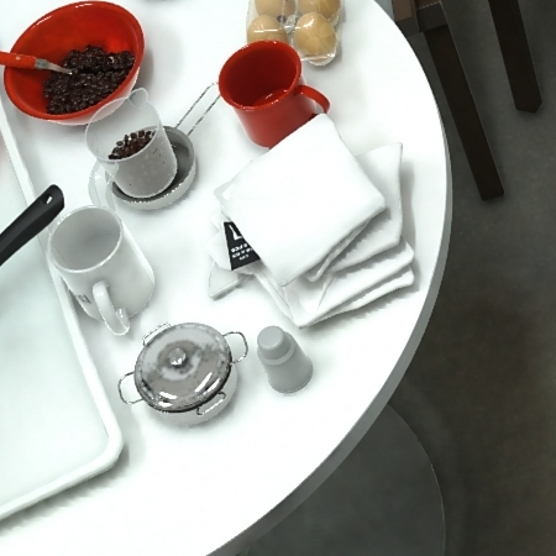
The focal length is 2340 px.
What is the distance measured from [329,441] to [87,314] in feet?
1.063

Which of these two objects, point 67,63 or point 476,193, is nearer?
point 67,63

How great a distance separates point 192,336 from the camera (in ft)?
7.569

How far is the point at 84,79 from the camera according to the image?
2572 mm

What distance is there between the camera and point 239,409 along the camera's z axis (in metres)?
2.308

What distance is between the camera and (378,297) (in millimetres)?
2310

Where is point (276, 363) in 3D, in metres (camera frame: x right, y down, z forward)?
(-0.002, 0.083, 2.262)

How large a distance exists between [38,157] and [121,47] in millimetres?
156

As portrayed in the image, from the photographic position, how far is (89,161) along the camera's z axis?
2.541m

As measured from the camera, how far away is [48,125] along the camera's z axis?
2.587 metres

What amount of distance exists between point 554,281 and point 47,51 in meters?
0.863

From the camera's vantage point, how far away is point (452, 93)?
3094mm

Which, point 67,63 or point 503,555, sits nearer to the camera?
point 67,63

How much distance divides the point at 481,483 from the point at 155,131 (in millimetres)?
779

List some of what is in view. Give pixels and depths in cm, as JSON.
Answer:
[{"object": "domed lid", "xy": [173, 371], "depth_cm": 229.2}, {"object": "white mug", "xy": [98, 268], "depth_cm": 233.1}, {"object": "small grey pan", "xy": [187, 173], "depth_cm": 245.8}, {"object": "red mug", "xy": [265, 73], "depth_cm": 248.7}, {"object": "folded cloths", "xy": [307, 214], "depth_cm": 231.4}]

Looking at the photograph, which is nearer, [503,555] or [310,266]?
[310,266]

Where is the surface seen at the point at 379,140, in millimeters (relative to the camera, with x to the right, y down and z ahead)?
(106, -144, 2439)

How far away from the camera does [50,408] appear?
7.784 ft
